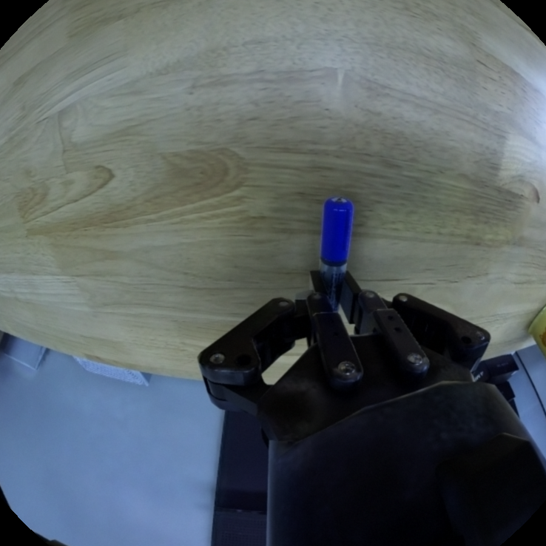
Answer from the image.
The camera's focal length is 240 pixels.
[INFO] depth at the spot at [156, 53]: 0.090 metres.
[INFO] nearer of the spot at [297, 35] and the spot at [231, 530]: The spot at [297, 35].
[INFO] the spot at [148, 50] camera range: 0.087 metres.
